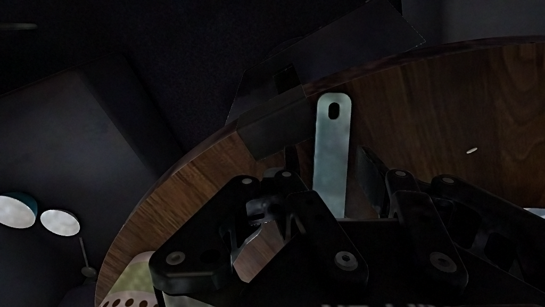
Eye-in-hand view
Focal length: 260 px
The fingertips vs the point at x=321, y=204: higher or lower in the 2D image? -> The fingertips are higher in the 2D image.
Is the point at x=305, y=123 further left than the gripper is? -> Yes.
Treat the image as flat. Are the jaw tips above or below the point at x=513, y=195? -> In the image, the jaw tips are above the point at x=513, y=195.
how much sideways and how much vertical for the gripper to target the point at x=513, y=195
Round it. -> In the wrist camera view, aligning the jaws with the point at x=513, y=195 takes a move of 0.16m right and 0.04m down.
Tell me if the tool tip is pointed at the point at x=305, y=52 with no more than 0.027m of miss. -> No.
